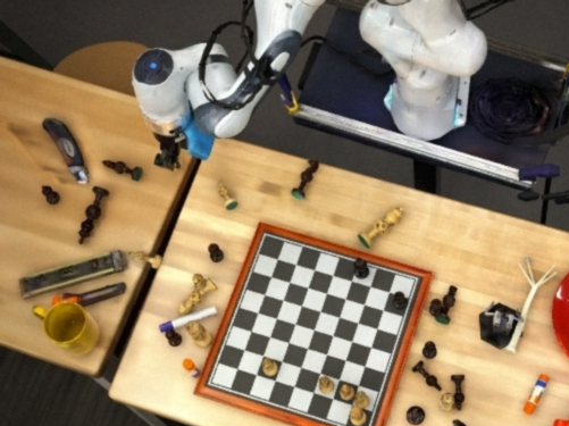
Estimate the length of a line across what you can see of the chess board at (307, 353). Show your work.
Physical span ≈ 37.5 cm
Opposite edges: (285, 423), (342, 245)
Span in pixels = √((342 − 285)² + (423 − 245)²) = 187 px
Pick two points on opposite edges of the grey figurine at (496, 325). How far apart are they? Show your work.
Physical span ≈ 8.4 cm
Opposite edges: (487, 342), (507, 306)
Span in pixels = √((507 − 487)² + (342 − 306)²) = 41 px
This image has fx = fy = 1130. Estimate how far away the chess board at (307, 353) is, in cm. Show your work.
Distance = focal length × physical span / span in pixels = 1130 × 37.5 / 187 = 226.6 cm
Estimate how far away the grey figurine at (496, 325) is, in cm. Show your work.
Distance = focal length × physical span / span in pixels = 1130 × 8.4 / 41 = 231.5 cm
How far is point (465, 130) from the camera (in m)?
2.490
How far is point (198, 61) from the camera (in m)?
1.975
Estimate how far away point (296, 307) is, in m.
2.251
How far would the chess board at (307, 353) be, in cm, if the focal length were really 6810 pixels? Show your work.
Distance = focal length × physical span / span in pixels = 6810 × 37.5 / 187 = 1365.6 cm
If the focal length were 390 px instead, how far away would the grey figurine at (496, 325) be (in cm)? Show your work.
Distance = focal length × physical span / span in pixels = 390 × 8.4 / 41 = 79.9 cm
